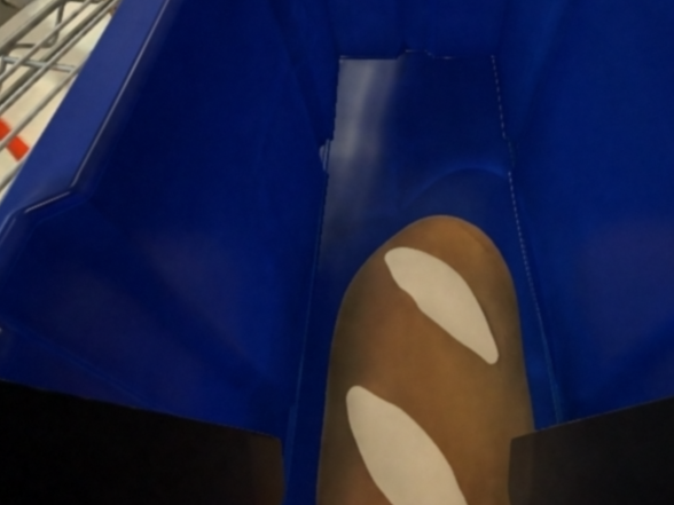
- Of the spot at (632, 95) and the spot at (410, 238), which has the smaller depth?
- the spot at (632, 95)
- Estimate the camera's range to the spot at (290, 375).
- 17.8 cm
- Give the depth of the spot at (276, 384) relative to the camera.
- 16.4 cm
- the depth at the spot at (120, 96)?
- 9.3 cm
